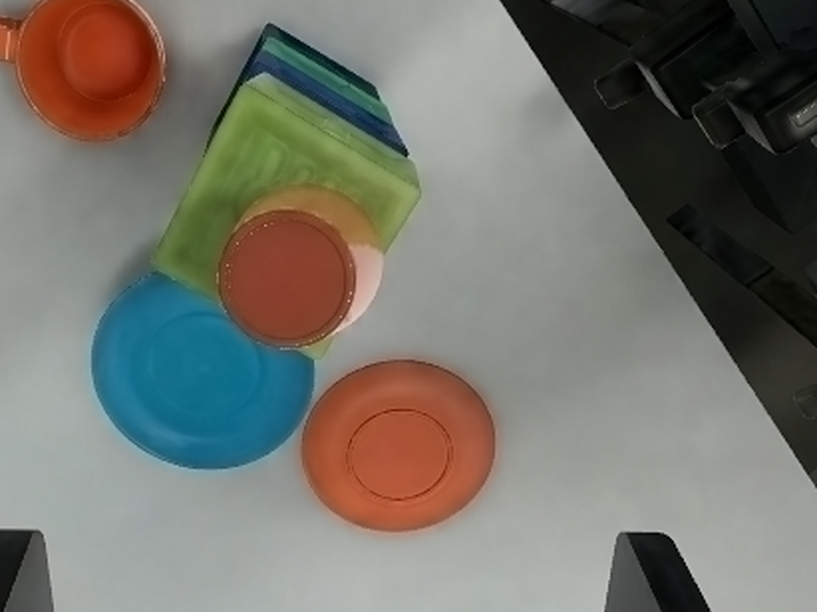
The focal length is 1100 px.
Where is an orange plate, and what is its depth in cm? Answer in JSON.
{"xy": [426, 471], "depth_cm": 55.2}
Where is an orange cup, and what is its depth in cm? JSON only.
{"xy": [106, 48], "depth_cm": 46.6}
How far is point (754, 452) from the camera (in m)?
0.560
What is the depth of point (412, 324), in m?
0.527
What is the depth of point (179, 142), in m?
0.487
